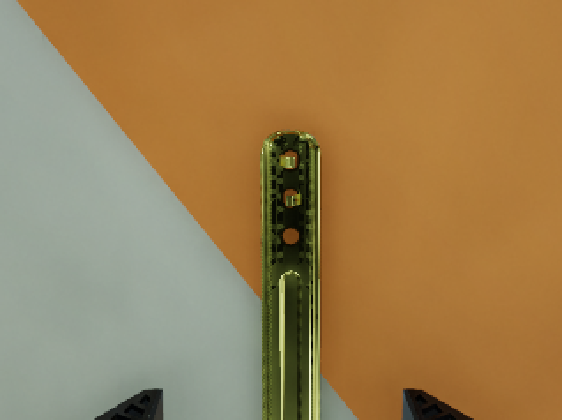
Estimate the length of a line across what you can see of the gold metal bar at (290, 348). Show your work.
Physical size ≈ 1.6 cm
Endpoints: (261, 348), (319, 348)
Size in the image = 319 - 261 = 58 px
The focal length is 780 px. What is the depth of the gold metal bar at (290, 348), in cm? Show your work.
Depth = focal length · physical size / size in the image = 780 · 1.6 / 58 = 21.5 cm
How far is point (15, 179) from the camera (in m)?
0.216
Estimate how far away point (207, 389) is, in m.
0.222
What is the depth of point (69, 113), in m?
0.213
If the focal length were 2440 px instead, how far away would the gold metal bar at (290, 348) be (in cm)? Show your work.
Depth = focal length · physical size / size in the image = 2440 · 1.6 / 58 = 67.3 cm
